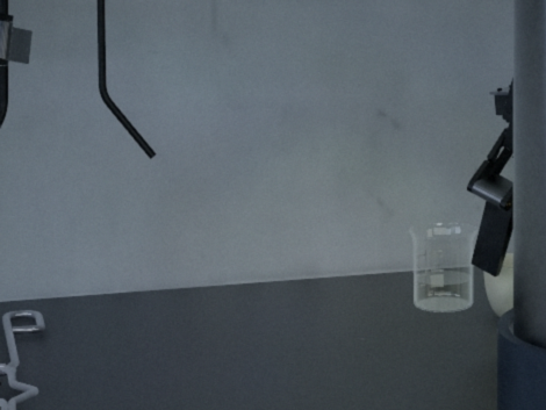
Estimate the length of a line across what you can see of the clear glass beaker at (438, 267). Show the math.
Actual size ≈ 4.5 cm
Endpoints: (413, 267), (472, 267)
Size in pixels = 472 - 413 = 59 px
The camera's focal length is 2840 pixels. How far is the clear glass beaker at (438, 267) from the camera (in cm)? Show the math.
Distance from the camera = focal length * actual size / size in pixels = 2840 * 4.5 / 59 = 216.6 cm
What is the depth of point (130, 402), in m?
1.969
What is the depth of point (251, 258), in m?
2.278
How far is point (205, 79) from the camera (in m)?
2.231
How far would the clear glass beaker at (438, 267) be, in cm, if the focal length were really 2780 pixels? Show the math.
Distance from the camera = focal length * actual size / size in pixels = 2780 * 4.5 / 59 = 212.0 cm
